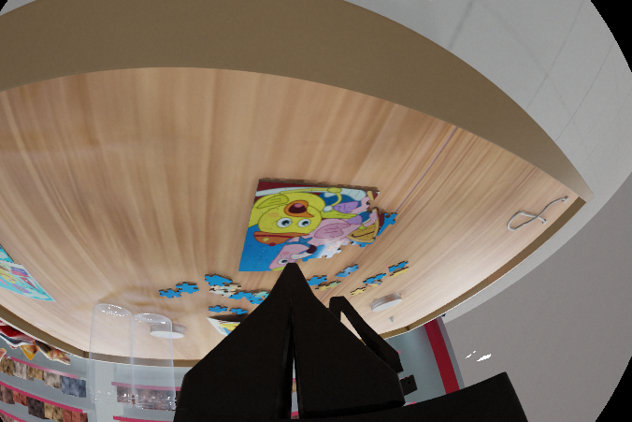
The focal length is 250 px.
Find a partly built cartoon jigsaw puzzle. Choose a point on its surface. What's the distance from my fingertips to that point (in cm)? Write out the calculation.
Where the fingertips would meet: at (292, 272), depth ≈ 11.3 cm
Partly built cartoon jigsaw puzzle: at (342, 231), depth ≈ 17.8 cm
Ahead = object depth - fingertip depth = 17.8 - 11.3 = 6.5 cm
Right of the fingertips ≈ 3.5 cm
Down from the fingertips ≈ -1.4 cm
Straight-line distance = √(ahead² + right² + down²) = √(6.5² + 3.5² + (-1.4)²) = 7.5 cm
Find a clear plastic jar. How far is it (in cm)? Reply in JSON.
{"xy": [111, 321], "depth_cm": 20.6}
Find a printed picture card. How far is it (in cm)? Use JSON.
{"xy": [30, 286], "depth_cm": 16.1}
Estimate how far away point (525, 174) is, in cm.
17.8
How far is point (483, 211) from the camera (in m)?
0.216
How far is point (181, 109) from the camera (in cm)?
8.6
